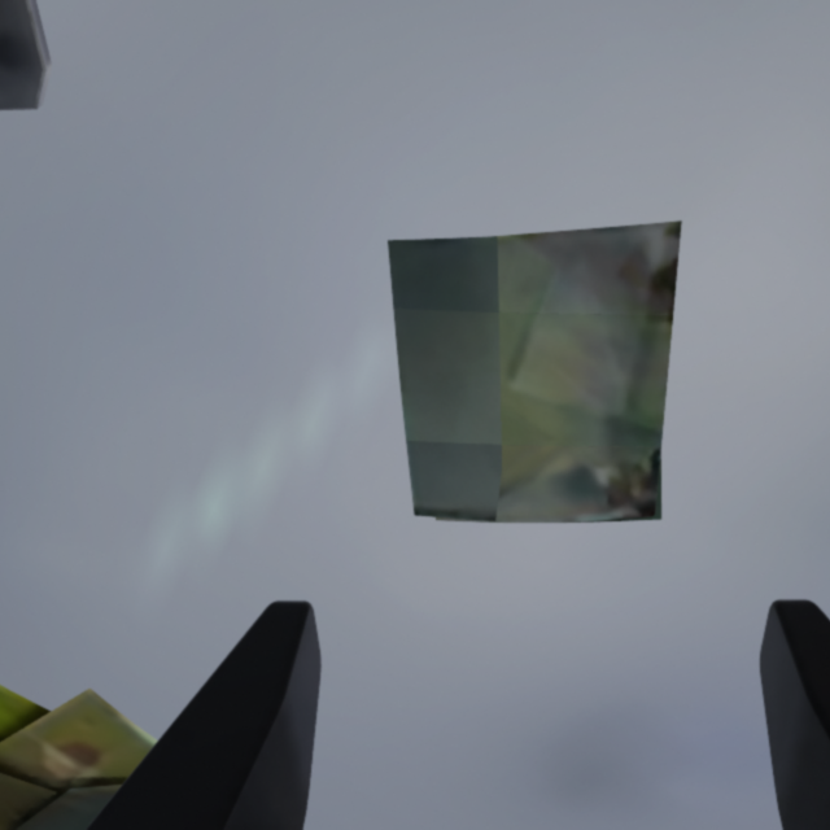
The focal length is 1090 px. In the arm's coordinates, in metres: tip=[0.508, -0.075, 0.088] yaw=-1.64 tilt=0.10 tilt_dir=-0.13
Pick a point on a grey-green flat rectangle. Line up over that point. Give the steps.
Grey-green flat rectangle: pixel (582, 362)
Where the gripper would land: (532, 419)
Error right in the picture ≈ 0.007 m
Error up in the picture ≈ 0.010 m
Picture right, in the arm's axes = (cos(yaw), sin(yaw)) = (cos(-1.64), sin(-1.64)) = (-0.069, -0.998)
Picture up, in the arm's axes = (-sin(yaw), cos(yaw)) = (0.998, -0.069)
Move = error right × picture right + error up × picture up = 0.007 × (-0.069, -0.998) + 0.010 × (0.998, -0.069) = (0.009, -0.008) m
Goal = tip + move = (0.508, -0.075) + (0.009, -0.008) = (0.517, -0.083) m
Distance to move = √(0.009² + (-0.008)²) = 0.012 m
Already lined up (within 0.02 m)? 0.012 < 0.02, so yes
